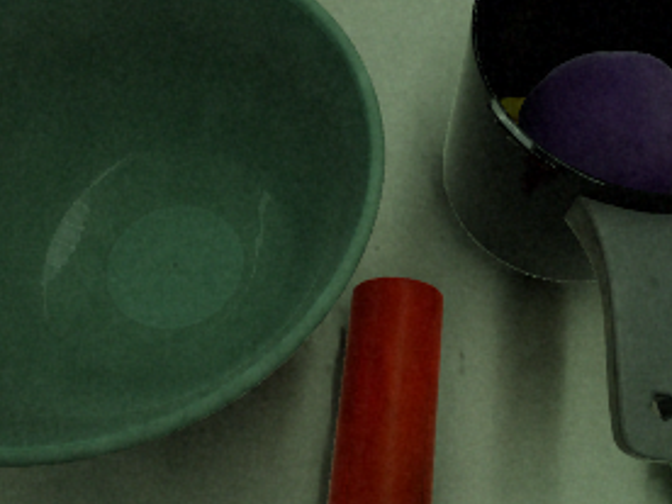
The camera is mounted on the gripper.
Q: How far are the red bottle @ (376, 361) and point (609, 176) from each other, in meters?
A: Roughly 0.097 m.
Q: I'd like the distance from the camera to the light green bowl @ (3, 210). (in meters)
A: Roughly 0.215 m.
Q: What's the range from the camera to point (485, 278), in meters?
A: Roughly 0.226 m.
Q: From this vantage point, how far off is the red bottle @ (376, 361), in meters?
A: Roughly 0.178 m.
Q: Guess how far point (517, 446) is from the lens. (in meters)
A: Roughly 0.194 m.
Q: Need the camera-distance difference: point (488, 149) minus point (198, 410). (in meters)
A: Roughly 0.055 m.
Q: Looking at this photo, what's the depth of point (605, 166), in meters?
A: Roughly 0.167 m.
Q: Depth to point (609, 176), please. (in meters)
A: Roughly 0.167 m.
